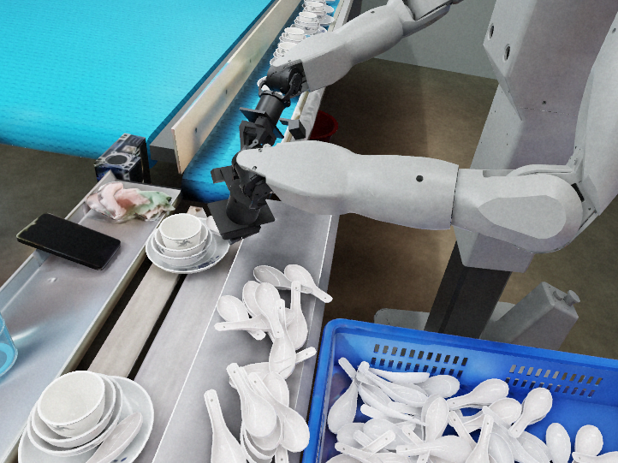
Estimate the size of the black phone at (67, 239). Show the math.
Physical size ≈ 15.4 cm
Edges: (27, 225), (112, 256)
Size in pixels = √((112 − 27)² + (256 − 225)²) = 90 px
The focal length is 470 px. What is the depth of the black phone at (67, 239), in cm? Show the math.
Depth = focal length × physical size / size in pixels = 470 × 15.4 / 90 = 80.4 cm
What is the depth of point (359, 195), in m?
0.675
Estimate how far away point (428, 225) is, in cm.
67.2
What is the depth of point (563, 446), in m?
0.791
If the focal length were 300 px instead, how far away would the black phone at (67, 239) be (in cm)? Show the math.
Depth = focal length × physical size / size in pixels = 300 × 15.4 / 90 = 51.3 cm
